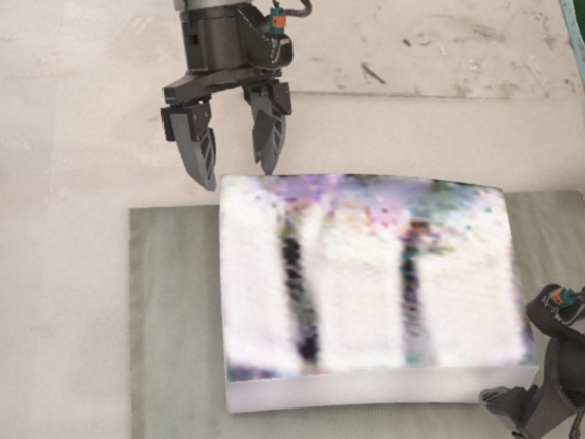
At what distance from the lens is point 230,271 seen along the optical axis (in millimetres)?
997

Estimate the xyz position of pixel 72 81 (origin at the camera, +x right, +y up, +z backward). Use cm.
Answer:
(-24.4, 15.3, -121.3)

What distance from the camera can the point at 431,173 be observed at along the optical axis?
1157mm

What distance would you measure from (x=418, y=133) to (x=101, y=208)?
354mm

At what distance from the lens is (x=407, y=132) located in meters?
1.19

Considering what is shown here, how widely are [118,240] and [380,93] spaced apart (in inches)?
13.65

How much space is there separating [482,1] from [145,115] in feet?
1.46

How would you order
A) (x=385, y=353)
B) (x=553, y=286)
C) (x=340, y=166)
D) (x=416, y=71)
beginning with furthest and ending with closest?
(x=416, y=71) > (x=340, y=166) > (x=385, y=353) > (x=553, y=286)

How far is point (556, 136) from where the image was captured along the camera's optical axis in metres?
1.20

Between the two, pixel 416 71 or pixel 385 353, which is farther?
pixel 416 71

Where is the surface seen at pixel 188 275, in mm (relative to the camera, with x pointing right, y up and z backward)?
(-101, -55, -1058)

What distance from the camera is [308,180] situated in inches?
41.50

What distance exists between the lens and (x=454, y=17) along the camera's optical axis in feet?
4.29

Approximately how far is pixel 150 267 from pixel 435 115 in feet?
1.21

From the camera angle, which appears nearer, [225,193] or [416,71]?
[225,193]

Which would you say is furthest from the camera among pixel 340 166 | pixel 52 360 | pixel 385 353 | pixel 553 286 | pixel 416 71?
pixel 416 71

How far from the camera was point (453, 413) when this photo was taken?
3.216 feet

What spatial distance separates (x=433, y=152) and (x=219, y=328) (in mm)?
320

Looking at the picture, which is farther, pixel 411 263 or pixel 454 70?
pixel 454 70

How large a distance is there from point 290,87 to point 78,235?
0.985 feet

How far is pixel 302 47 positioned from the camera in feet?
4.15

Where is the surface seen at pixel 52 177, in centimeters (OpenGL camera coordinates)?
(-24.8, 4.4, -113.0)

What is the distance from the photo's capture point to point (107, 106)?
3.915 ft
